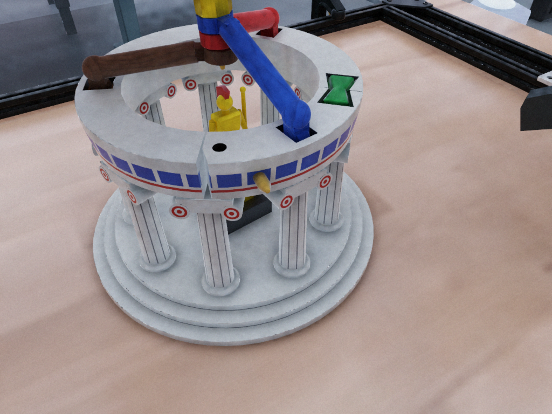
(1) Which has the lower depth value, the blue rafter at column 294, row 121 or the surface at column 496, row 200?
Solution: I'd say the blue rafter at column 294, row 121.
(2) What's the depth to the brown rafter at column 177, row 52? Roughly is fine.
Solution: I'd say 27 cm.
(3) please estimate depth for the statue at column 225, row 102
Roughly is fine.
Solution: 30 cm, roughly.
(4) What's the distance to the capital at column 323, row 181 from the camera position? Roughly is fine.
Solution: That's 27 cm.
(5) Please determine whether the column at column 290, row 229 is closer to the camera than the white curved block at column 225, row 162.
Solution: No
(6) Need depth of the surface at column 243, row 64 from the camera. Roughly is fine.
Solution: The camera is 24 cm from the surface at column 243, row 64.
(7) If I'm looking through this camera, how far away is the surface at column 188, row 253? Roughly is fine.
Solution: That's 33 cm.
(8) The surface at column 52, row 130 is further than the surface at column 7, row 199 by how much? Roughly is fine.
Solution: 8 cm.
